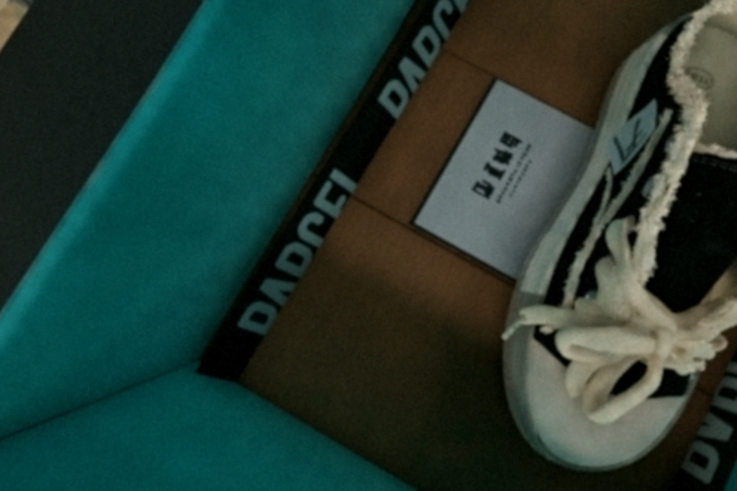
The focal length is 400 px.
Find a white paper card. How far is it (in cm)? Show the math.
Pixel: (499, 197)
Edges: (462, 252), (548, 105)
Size in pixels = sqrt((548 - 462)^2 + (252 - 105)^2) = 170 px
Physical size ≈ 11.0 cm
Distance from the camera = focal length * physical size / size in pixels = 400 * 11.0 / 170 = 25.9 cm
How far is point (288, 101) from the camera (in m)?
0.18
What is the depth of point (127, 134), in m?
0.11
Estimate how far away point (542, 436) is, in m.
0.20
